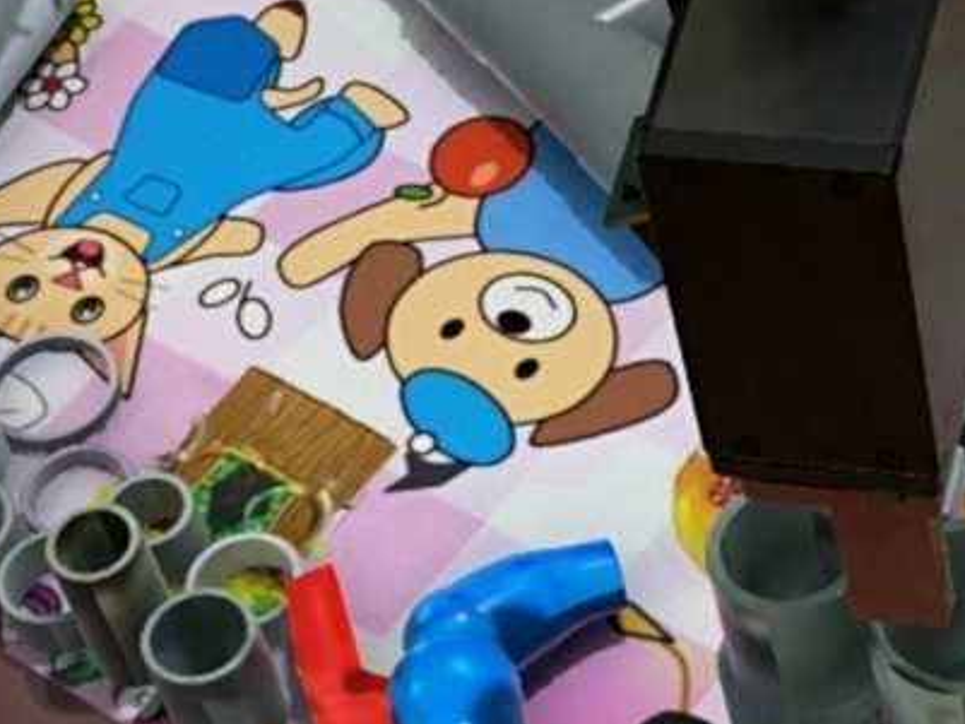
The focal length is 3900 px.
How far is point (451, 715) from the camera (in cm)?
92.3
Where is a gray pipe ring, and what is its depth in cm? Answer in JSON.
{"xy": [212, 710], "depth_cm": 94.4}
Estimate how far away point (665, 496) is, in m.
0.99
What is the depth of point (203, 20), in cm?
110.3
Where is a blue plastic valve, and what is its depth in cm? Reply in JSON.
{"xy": [460, 628], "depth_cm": 93.9}
